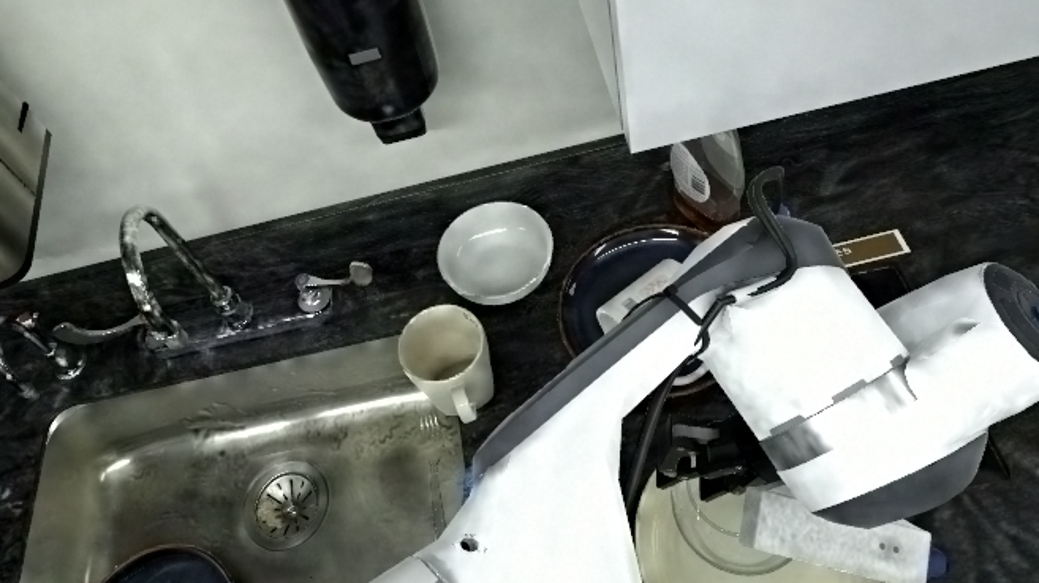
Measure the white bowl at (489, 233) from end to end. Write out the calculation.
Real size ~ 14.2 cm
Endpoints: (456, 292), (536, 211)
Size in the image = sqrt((536 - 456)**2 + (292 - 211)**2) = 114 px
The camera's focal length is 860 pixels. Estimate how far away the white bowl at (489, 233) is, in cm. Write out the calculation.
Distance from the camera = focal length * real size / size in the image = 860 * 14.2 / 114 = 107.1 cm
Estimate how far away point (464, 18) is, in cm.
85.6
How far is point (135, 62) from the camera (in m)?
0.850
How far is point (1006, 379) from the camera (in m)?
0.450
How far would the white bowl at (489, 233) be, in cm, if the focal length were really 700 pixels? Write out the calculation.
Distance from the camera = focal length * real size / size in the image = 700 * 14.2 / 114 = 87.2 cm
